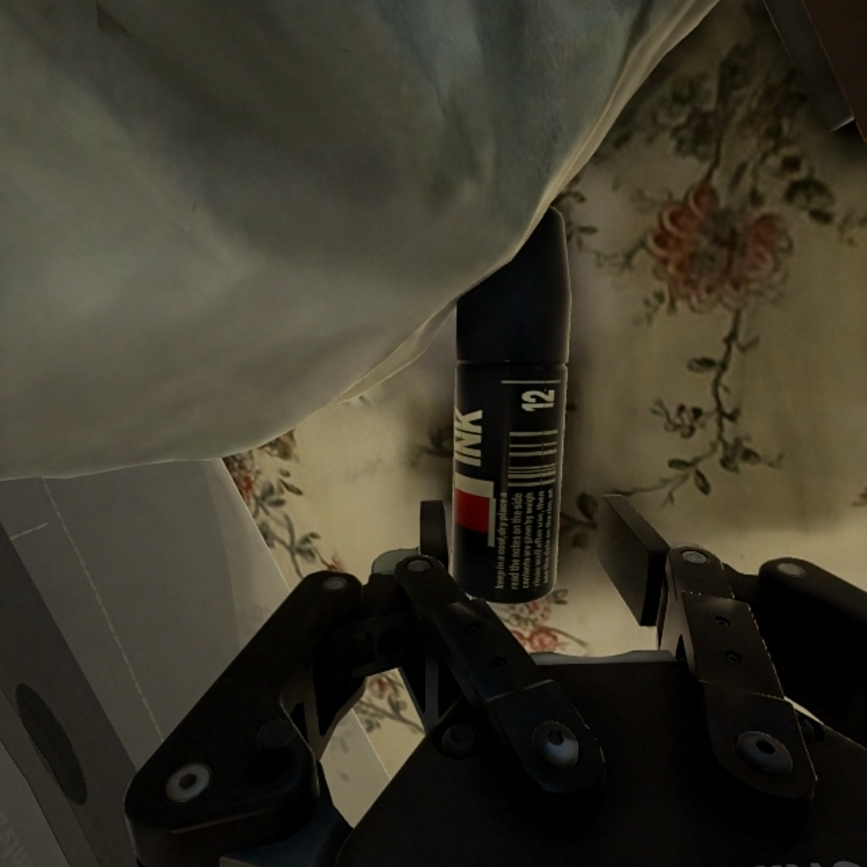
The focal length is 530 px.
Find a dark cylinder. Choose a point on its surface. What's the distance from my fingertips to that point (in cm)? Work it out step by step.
Where the fingertips would meet: pixel (517, 523), depth: about 17.0 cm
Dark cylinder: pixel (519, 457), depth: about 15.4 cm
Ahead = object depth - fingertip depth = 15.4 - 17.0 = -1.6 cm
Right of the fingertips: about -0.2 cm
Down from the fingertips: about -2.2 cm
Straight-line distance = sqrt(ahead^2 + right^2 + down^2) = sqrt((-1.6)^2 + (-0.2)^2 + (-2.2)^2) = 2.7 cm
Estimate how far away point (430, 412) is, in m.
0.188
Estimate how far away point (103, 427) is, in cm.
6.6
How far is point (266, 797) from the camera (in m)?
0.067
